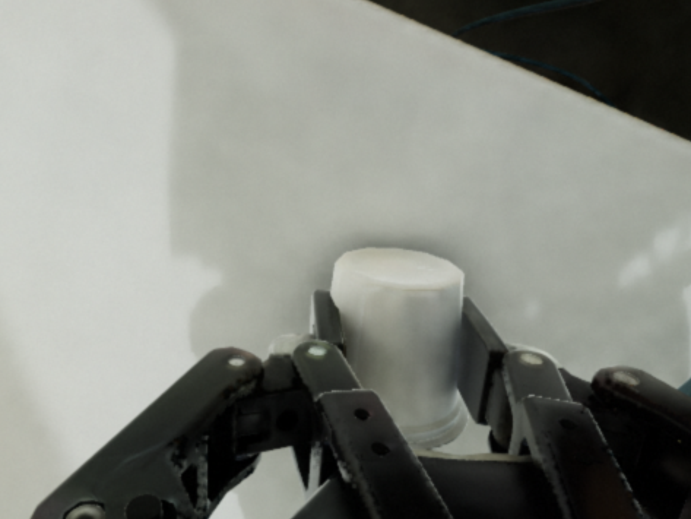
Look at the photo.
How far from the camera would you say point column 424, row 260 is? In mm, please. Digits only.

167

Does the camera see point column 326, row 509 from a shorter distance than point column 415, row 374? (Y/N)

Y

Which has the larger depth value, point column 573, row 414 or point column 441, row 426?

point column 441, row 426

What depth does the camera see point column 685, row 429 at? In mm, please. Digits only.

112

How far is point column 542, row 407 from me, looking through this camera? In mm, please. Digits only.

105

